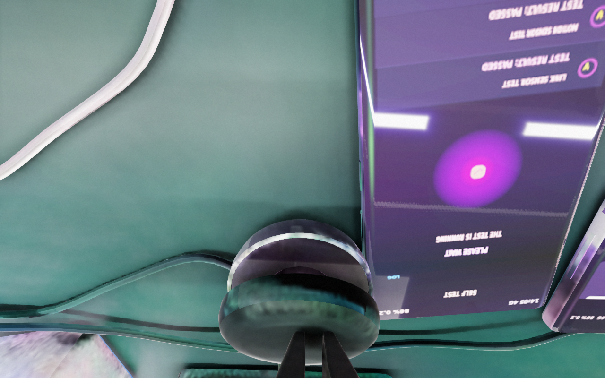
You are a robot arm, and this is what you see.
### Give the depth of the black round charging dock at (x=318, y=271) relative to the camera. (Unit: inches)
Measured from the camera, the black round charging dock at (x=318, y=271) is 4 inches away.

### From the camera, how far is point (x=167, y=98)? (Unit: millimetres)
The range from the camera to point (x=167, y=98) is 97 millimetres.

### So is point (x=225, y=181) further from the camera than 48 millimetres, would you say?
yes

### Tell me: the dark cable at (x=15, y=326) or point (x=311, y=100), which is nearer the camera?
In this photo, of the dark cable at (x=15, y=326) and point (x=311, y=100), the one closer to the camera is point (x=311, y=100).

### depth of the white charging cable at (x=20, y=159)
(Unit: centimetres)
The distance between the lens and the white charging cable at (x=20, y=159) is 10 centimetres.

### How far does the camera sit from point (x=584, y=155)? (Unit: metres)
The camera is separated from point (x=584, y=155) by 0.09 metres.

